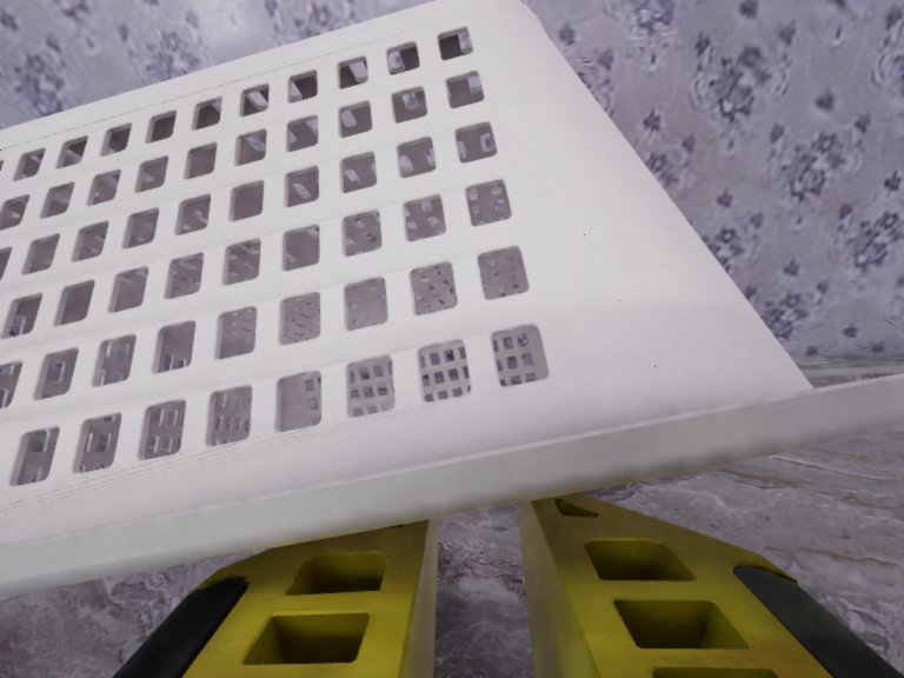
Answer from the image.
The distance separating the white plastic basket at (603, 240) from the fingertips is 5.0 cm.
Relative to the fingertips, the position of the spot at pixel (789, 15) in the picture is higher.
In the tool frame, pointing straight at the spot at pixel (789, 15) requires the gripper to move up.
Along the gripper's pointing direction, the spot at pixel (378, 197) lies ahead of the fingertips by 2.4 cm.
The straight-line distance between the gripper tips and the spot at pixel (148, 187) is 14.2 cm.
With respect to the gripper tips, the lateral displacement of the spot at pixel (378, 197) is 1.7 cm left.
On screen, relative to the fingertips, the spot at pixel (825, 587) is lower.
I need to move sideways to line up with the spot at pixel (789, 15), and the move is 21.4 cm right.
